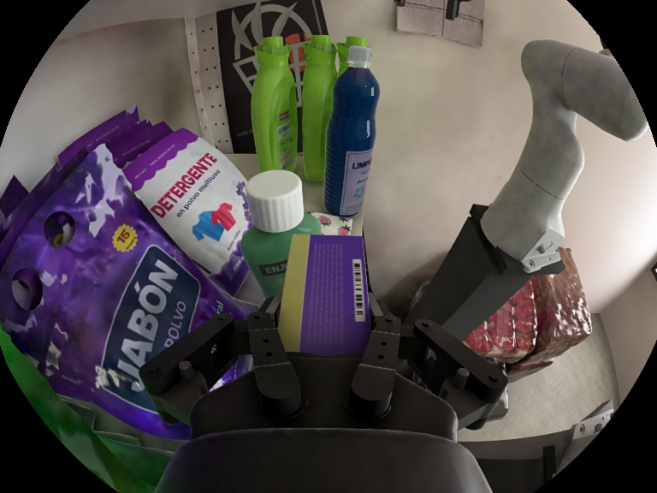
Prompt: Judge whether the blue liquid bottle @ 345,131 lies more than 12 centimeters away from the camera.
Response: yes

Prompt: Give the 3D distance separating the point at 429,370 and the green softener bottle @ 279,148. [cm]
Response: 43.3 centimeters

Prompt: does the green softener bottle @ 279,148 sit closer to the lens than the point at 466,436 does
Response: yes

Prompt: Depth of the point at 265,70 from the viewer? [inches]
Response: 12.5 inches

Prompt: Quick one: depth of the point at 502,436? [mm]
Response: 745 millimeters

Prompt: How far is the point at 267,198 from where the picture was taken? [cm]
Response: 15.5 centimeters

